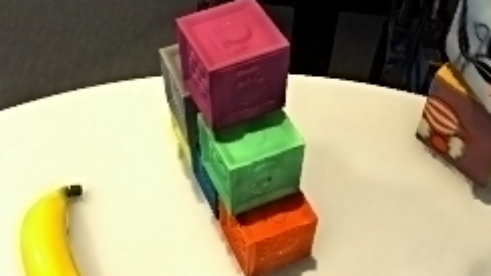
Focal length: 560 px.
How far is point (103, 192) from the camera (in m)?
0.48
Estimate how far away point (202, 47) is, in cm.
34.2
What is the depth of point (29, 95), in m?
1.59
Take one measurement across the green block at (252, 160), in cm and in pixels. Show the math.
Physical size ~ 6.3 cm
Edge pixels: (250, 119), (255, 207)
Size in the image = sqrt((255 - 250)**2 + (207 - 119)**2) = 88 px
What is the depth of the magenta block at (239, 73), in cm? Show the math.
Physical size ~ 7.6 cm
Edge pixels: (217, 6), (254, 118)
Size in the image = sqrt((254 - 217)**2 + (118 - 6)**2) = 118 px
Depth = focal length * physical size / size in the image = 560 * 7.6 / 118 = 36.1 cm
